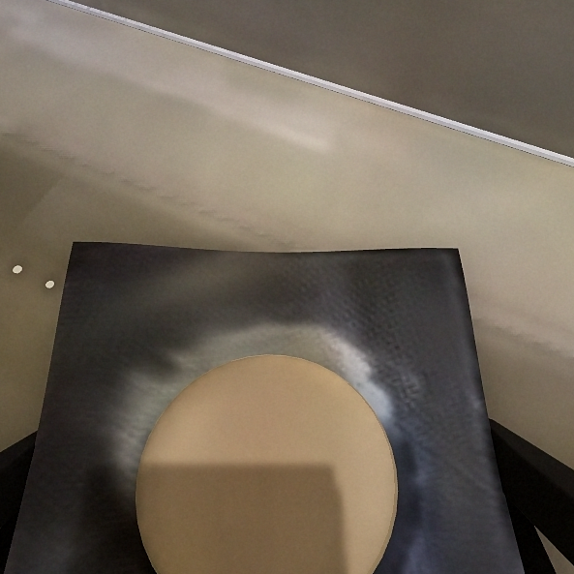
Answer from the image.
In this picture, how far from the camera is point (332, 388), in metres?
Approximately 0.102 m
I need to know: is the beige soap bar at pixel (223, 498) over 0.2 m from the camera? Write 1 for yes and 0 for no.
0
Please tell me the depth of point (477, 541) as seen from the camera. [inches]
Approximately 3.6 in
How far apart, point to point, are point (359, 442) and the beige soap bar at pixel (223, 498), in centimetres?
Approximately 2.7 cm
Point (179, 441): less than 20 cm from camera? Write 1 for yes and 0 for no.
1
